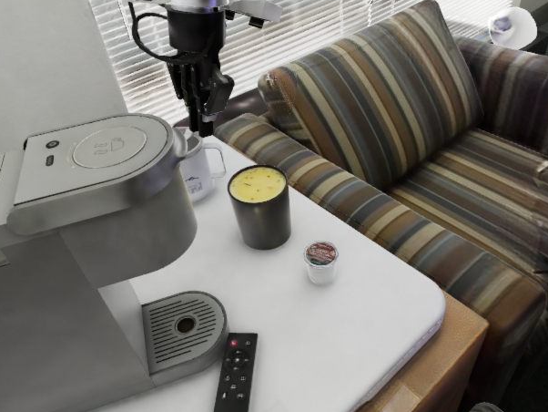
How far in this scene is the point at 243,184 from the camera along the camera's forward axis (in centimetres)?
67.0

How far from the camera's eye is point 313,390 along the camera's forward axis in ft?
1.739

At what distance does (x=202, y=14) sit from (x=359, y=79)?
570 millimetres

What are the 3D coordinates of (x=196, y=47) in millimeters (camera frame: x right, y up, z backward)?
(-99, 202, -577)

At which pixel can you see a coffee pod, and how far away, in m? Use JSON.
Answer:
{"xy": [324, 261], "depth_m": 0.611}

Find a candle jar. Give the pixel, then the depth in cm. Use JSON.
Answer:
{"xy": [271, 212], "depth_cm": 64.4}

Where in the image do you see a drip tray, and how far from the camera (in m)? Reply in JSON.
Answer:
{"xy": [181, 348], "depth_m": 0.554}

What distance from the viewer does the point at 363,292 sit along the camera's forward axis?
2.042 feet

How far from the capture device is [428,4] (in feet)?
3.944

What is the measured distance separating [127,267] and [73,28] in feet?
2.847

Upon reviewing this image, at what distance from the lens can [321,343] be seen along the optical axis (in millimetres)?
573

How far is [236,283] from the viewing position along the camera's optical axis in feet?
2.160

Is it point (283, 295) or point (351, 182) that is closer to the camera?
point (283, 295)

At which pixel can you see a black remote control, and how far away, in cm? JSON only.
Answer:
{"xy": [237, 391], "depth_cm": 52.3}

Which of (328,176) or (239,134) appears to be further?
(239,134)

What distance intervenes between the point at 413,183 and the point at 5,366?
36.98 inches

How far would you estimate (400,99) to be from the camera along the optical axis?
108.9 cm

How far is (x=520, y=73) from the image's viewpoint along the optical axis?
115.1cm

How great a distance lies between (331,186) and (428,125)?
1.359ft

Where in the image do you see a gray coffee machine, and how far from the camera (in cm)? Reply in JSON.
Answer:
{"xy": [68, 206], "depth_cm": 35.4}

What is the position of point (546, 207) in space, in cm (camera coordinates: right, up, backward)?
(62.2, -0.3, -102.6)

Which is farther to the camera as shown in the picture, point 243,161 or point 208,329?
point 243,161
